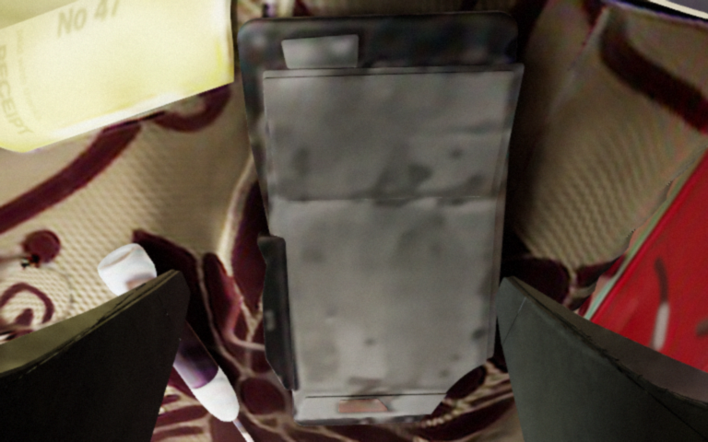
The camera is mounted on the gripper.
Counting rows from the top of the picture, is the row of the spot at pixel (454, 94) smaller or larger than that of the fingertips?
smaller

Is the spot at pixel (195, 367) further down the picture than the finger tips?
yes

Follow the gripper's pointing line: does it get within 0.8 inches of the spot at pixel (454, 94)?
no

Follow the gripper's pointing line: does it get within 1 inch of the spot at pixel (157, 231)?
no

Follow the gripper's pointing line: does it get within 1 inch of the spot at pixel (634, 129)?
no

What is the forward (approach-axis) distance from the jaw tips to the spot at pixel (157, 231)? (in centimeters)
~2.2 centimeters

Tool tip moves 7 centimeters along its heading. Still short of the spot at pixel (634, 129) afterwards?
no

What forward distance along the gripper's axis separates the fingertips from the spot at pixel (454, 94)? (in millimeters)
~33 millimeters

